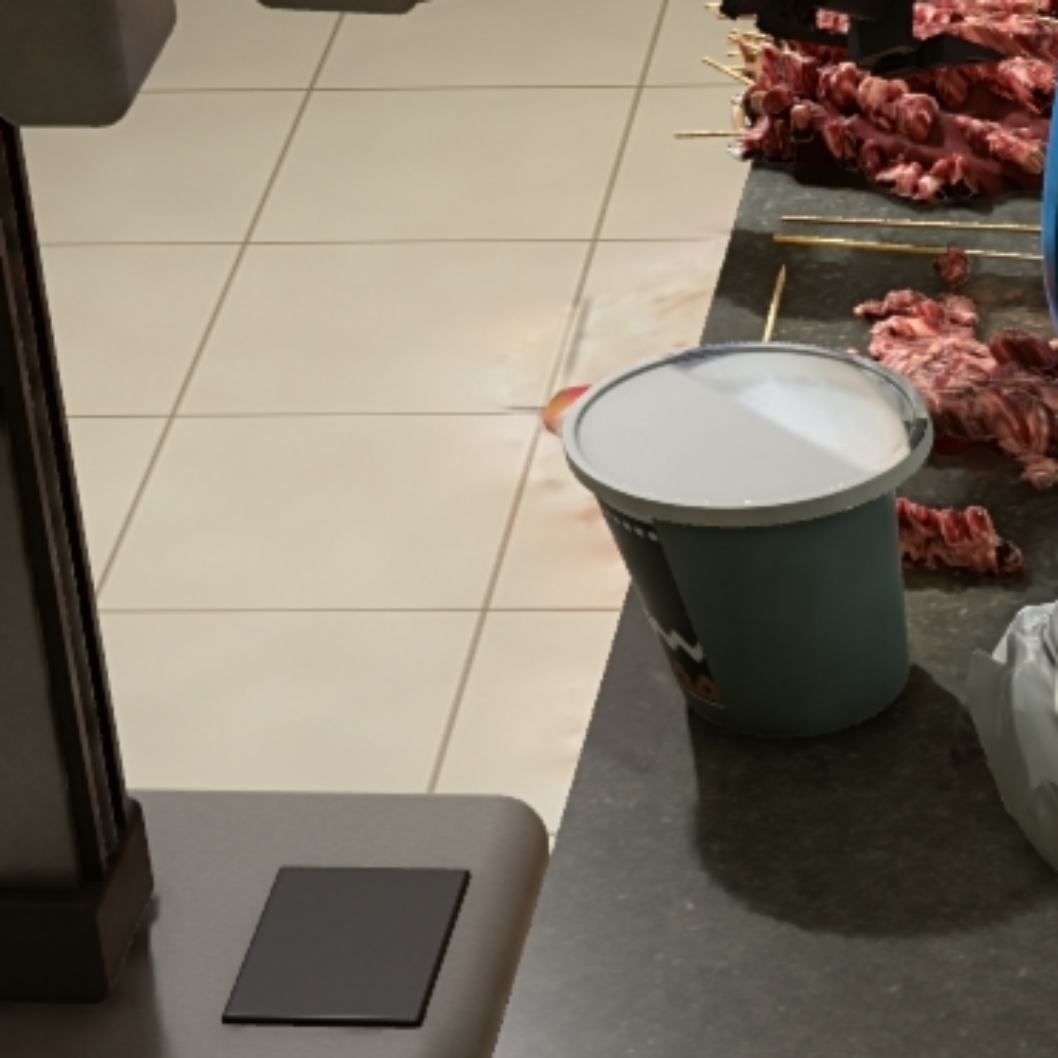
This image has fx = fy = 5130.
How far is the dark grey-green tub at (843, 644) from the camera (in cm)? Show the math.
True span ~ 15.0 cm
Edges: (649, 617), (904, 610)
Span in pixels = sqrt((904 - 649)**2 + (617 - 610)**2) = 255 px
Distance from the camera = focal length * true span / span in pixels = 5130 * 15.0 / 255 = 301.8 cm
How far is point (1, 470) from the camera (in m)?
3.594
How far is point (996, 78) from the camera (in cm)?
362.6
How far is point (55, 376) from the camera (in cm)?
364.6
